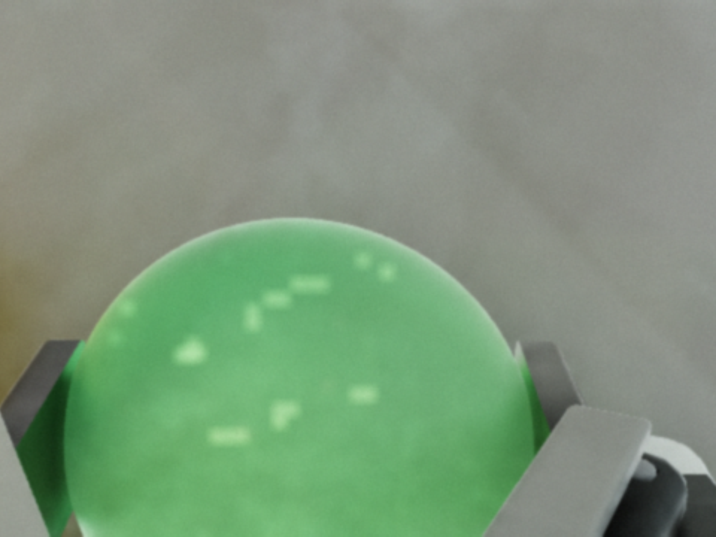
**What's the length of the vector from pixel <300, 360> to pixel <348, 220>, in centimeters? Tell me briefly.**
approx 10.0 cm

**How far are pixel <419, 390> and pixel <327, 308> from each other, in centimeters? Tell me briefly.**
approx 1.6 cm

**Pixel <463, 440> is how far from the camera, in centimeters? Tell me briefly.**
Maybe 14.4 cm.

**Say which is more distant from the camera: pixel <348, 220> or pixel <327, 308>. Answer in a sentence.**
Pixel <348, 220> lies farther out.

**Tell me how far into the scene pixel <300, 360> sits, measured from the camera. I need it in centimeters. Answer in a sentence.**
Pixel <300, 360> sits about 14.0 cm away.

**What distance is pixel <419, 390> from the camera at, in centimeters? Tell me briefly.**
14.2 cm from the camera.

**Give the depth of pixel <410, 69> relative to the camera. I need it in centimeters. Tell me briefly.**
Maybe 25.8 cm.

